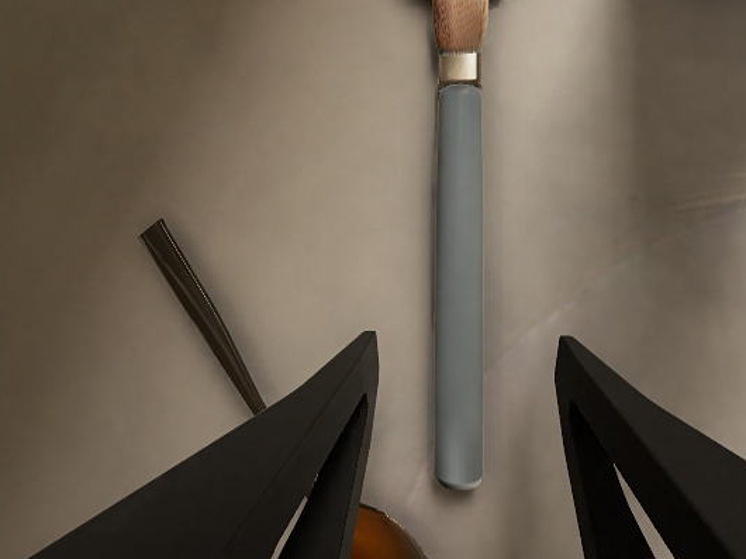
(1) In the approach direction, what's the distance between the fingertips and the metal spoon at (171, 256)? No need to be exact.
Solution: That'd be 4 cm.
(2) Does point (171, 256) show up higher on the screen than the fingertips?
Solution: Yes.
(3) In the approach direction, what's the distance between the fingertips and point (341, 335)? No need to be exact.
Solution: That'd be 3 cm.
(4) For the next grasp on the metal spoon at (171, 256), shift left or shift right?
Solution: Left, judging by the image.
